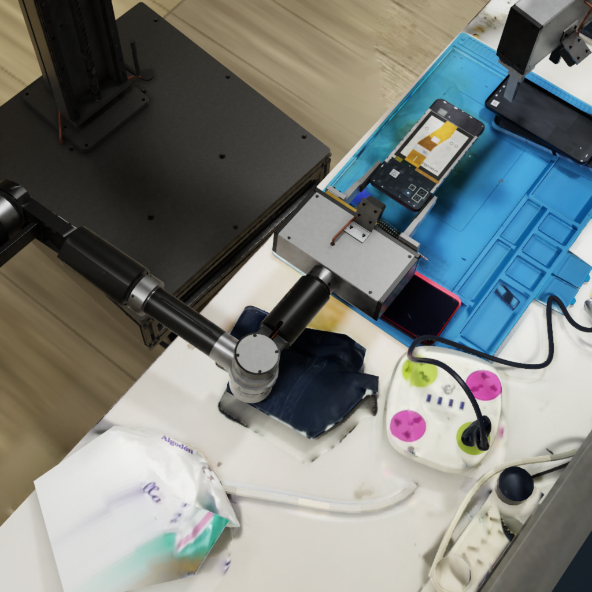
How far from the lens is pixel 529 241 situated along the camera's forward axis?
1.265 metres

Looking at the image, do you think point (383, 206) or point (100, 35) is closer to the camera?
point (383, 206)

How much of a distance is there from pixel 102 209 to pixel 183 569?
918 millimetres

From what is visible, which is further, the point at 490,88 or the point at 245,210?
the point at 245,210

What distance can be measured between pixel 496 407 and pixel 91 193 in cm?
97.2

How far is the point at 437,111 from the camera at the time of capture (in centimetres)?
123.1

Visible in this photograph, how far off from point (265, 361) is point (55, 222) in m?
0.302

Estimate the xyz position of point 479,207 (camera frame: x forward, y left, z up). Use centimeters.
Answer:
(128.5, -24.5, 11.8)

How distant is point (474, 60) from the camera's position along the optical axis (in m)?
1.391

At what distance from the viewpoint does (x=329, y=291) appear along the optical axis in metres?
1.106

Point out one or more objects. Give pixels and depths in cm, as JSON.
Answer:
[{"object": "black power cable", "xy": [443, 366], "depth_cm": 104.9}, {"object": "white plastic bag", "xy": [146, 518], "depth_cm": 105.8}]

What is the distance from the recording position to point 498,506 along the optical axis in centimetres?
108.5

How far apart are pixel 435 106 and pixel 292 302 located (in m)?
0.347

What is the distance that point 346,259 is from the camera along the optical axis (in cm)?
110.7

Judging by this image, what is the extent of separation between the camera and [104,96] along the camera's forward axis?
6.015 feet

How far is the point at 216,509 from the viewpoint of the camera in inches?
42.48

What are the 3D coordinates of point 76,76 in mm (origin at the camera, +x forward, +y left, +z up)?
(1781, 407, 407)

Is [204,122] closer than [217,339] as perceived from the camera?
No
